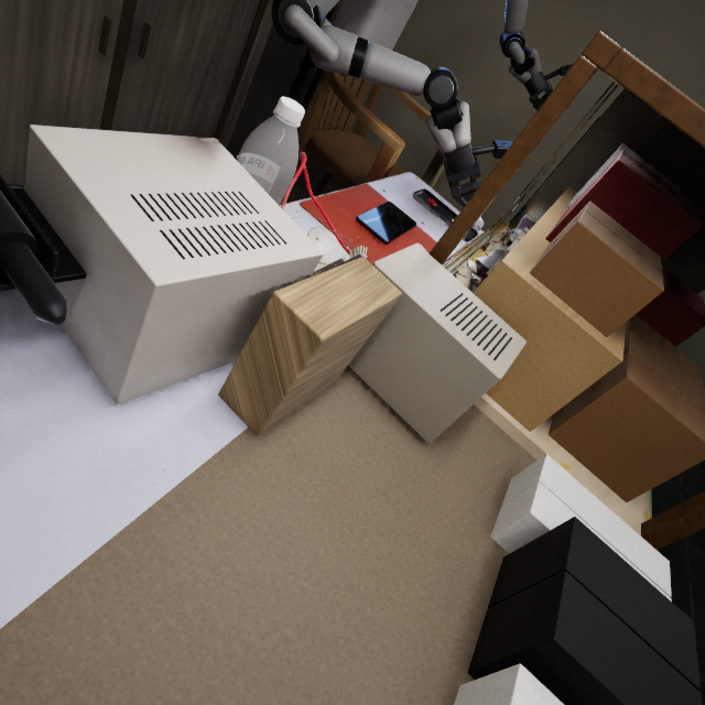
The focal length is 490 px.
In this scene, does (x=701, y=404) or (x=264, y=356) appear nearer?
(x=264, y=356)

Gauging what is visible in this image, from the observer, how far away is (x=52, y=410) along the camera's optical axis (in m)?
0.410

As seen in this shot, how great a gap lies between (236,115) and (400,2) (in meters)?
1.099

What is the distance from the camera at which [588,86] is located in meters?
2.388

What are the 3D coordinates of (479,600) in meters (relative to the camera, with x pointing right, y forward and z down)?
(0.129, 0.498, 0.251)

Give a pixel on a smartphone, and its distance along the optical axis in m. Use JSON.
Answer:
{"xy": [382, 228], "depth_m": 0.928}

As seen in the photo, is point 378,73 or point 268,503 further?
point 378,73

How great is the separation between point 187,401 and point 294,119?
0.318m

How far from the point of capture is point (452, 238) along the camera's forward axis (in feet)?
2.091

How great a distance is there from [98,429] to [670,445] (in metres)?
0.682

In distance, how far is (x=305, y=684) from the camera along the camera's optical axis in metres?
0.370

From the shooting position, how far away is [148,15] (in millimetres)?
1327

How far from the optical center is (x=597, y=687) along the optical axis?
0.374 meters

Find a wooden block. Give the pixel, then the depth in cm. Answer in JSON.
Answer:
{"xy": [263, 373], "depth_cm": 45.4}

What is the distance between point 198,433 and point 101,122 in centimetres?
137.0

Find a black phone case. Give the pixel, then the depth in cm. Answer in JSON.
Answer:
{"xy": [444, 216], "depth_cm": 116.7}

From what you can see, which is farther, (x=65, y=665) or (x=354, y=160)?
(x=354, y=160)

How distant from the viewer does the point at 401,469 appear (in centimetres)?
56.3

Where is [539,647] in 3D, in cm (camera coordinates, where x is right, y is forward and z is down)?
(14.6, 38.5, 23.1)

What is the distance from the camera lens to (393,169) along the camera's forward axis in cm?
214.2
